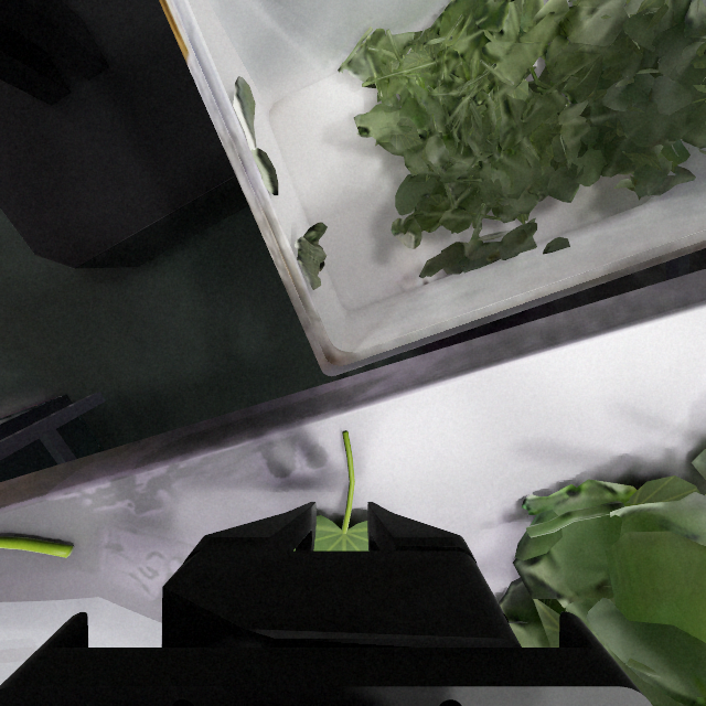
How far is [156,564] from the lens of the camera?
18.4 cm

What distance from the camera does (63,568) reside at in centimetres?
18.6

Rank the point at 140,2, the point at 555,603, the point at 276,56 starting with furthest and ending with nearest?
the point at 140,2 → the point at 276,56 → the point at 555,603

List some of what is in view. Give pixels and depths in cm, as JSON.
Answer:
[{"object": "leaves", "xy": [472, 103], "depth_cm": 46.5}]

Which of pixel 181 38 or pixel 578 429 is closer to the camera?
pixel 578 429

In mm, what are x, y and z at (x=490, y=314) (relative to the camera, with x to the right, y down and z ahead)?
(147, -41, 321)

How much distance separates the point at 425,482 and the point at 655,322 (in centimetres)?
13.5

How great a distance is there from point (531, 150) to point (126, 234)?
2.676 ft

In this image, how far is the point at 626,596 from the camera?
131 millimetres

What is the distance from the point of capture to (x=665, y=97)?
0.436 metres

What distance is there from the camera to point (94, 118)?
23.59 inches

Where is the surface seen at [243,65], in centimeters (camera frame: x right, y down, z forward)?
(-14.3, -37.4, 39.1)

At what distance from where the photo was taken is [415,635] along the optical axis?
5.2cm

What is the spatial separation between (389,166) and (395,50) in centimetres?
15.1

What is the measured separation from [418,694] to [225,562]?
47mm

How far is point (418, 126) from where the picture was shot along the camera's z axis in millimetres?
469

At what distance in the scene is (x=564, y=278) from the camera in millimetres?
310

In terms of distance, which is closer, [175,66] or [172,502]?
[172,502]
